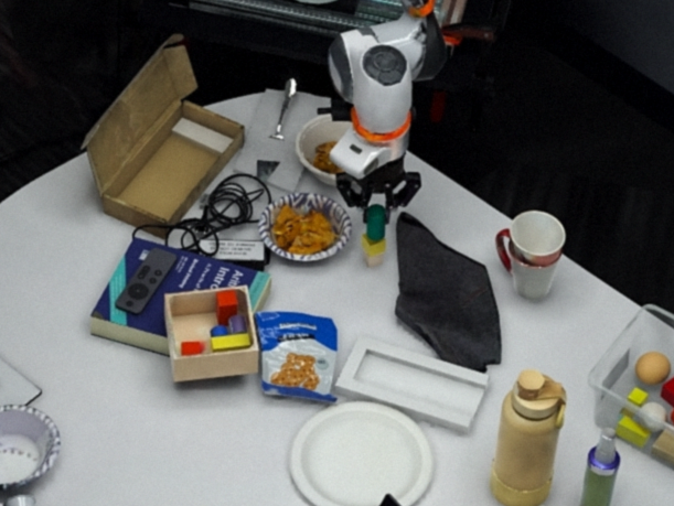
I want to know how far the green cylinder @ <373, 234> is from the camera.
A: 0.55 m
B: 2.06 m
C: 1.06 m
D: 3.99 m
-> D
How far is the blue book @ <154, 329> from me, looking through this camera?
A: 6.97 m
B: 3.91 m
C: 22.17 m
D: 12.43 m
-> B
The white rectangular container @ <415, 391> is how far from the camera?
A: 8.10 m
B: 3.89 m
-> B
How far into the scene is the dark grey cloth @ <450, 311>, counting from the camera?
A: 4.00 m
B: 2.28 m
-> A
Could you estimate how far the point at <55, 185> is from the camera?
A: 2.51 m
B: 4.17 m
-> B
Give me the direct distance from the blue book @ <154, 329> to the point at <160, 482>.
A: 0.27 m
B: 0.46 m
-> A
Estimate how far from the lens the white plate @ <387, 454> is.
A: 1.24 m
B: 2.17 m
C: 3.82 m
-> C
